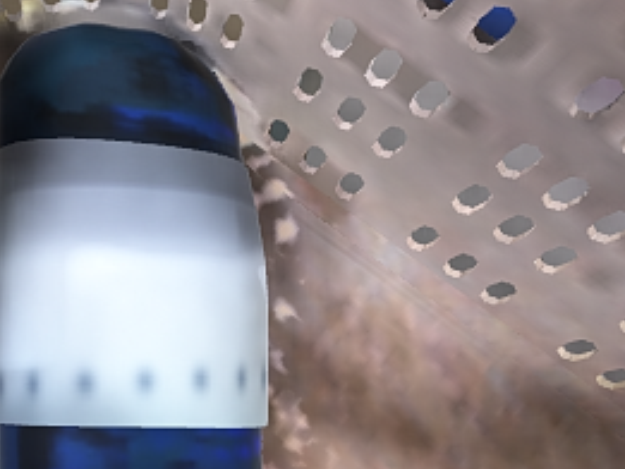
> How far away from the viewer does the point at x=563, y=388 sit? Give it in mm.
187 mm
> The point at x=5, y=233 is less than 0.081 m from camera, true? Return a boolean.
false
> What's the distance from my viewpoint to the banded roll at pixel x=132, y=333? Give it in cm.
12.9 cm
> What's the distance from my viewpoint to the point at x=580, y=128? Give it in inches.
5.3 in
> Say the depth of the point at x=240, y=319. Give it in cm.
14.1 cm
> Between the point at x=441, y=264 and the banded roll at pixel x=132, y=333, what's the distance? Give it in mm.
71 mm
